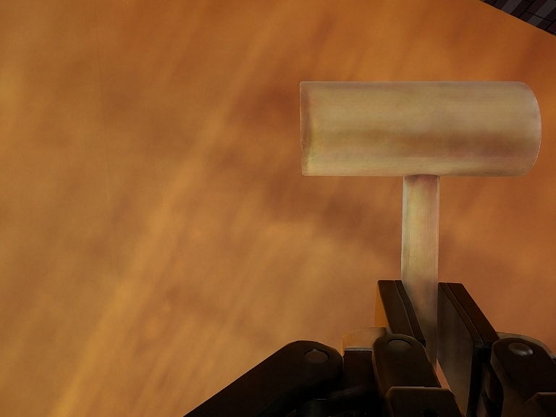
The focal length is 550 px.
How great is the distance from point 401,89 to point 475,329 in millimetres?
66

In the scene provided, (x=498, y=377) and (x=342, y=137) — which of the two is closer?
(x=498, y=377)

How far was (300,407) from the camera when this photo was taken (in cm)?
11.2

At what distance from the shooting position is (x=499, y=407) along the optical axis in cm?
12.3

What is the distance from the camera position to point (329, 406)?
0.110 m

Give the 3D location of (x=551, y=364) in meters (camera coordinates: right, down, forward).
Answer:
(0.056, 0.032, 0.112)

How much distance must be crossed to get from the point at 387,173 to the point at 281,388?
7.5 cm

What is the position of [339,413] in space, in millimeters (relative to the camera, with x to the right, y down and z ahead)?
(12, 41, 112)

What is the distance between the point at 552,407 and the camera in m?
0.092

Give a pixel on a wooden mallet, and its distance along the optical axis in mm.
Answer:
(439, 127), 145 mm

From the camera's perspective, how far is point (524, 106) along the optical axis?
5.74 inches

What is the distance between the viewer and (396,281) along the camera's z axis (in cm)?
16.0

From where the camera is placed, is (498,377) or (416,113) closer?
(498,377)

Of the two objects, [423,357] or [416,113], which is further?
[416,113]

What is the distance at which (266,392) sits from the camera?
0.102m

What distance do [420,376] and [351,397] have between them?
0.015 meters

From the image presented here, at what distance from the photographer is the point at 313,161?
151mm
